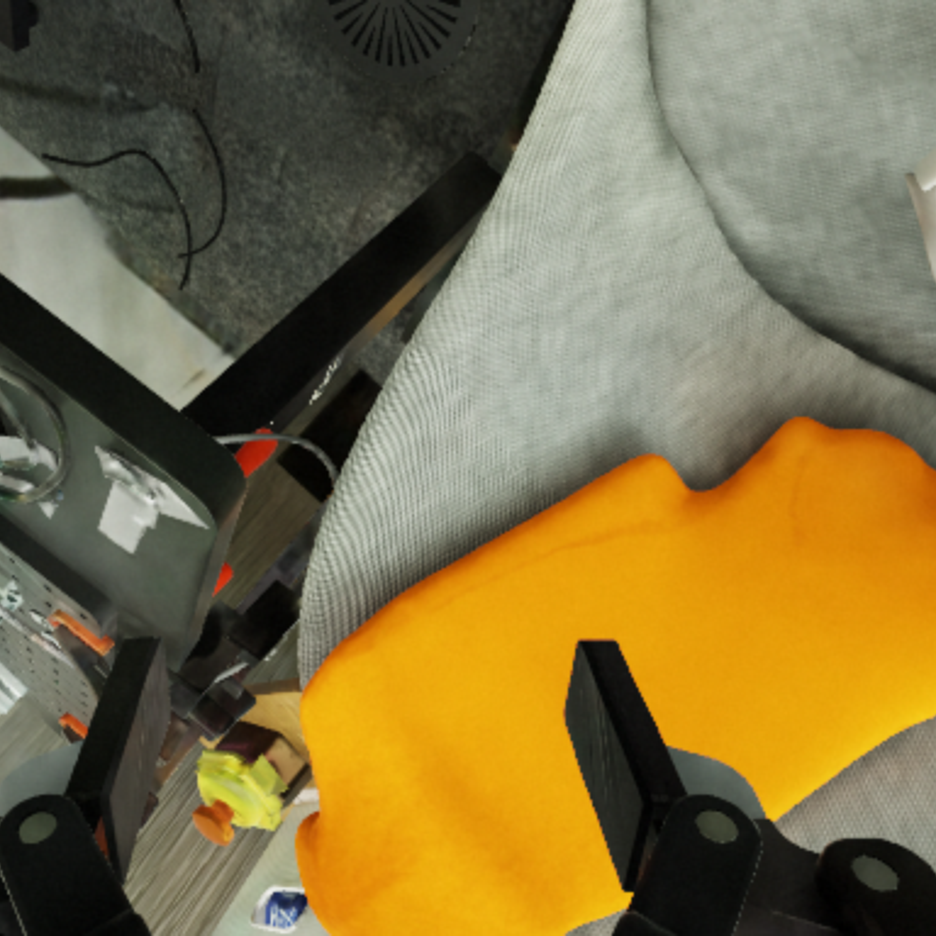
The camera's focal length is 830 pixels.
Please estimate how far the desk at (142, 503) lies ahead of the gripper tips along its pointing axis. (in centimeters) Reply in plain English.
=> The remaining forward travel before the fingers are even with the desk at (142, 503) is 16.0 centimeters.
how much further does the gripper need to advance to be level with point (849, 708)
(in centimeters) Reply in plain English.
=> Ignoring sideways offset, point (849, 708) is ahead of the fingertips along the gripper's pointing direction by 12.8 centimeters.
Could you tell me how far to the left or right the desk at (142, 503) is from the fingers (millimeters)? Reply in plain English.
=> The side-to-side move that centers the gripper on the desk at (142, 503) is 88 millimeters to the left.
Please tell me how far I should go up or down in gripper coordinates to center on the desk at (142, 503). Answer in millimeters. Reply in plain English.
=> The gripper's vertical error to the desk at (142, 503), expressed in its own frame, is 65 millimeters down.
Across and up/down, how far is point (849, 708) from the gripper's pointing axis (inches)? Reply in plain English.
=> Aligning the claw with point (849, 708) in the gripper frame takes 8.2 inches to the right and 5.8 inches down.
